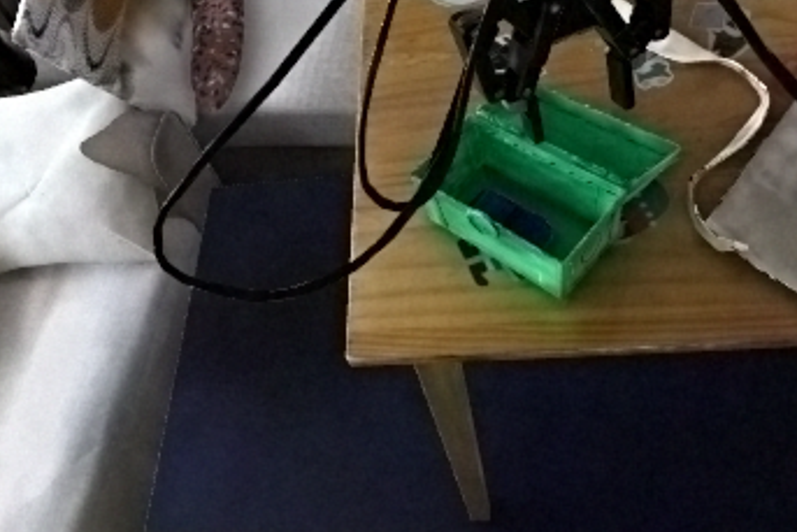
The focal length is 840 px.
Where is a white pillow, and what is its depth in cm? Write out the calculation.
Location: (3, 152)
Edge pixels: (12, 97), (38, 264)
Span in the image = √((38 − 12)² + (264 − 97)²) = 169 px
Physical span ≈ 32.3 cm
Depth = focal length × physical span ÷ span in the image = 840 × 32.3 ÷ 169 = 160.5 cm
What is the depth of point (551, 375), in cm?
112.9
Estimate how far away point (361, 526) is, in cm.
108.4
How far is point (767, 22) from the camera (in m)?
0.72
